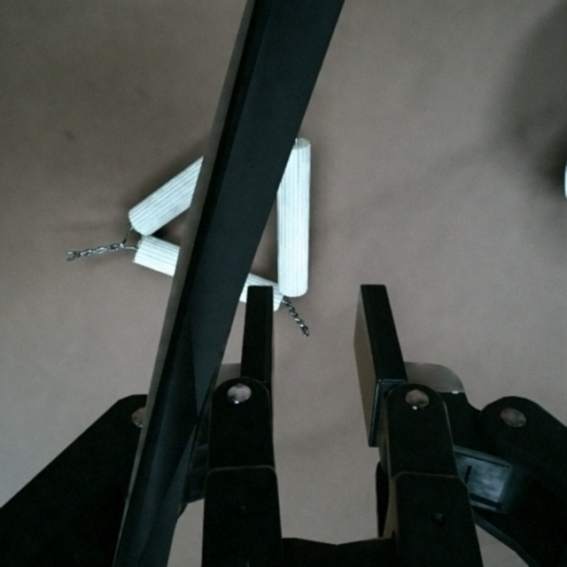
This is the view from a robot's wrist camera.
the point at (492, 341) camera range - 23.6 centimetres
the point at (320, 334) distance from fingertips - 7.3 centimetres
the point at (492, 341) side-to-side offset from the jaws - right 7.5 centimetres
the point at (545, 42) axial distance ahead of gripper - 5.4 centimetres
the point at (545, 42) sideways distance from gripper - right 6.8 centimetres
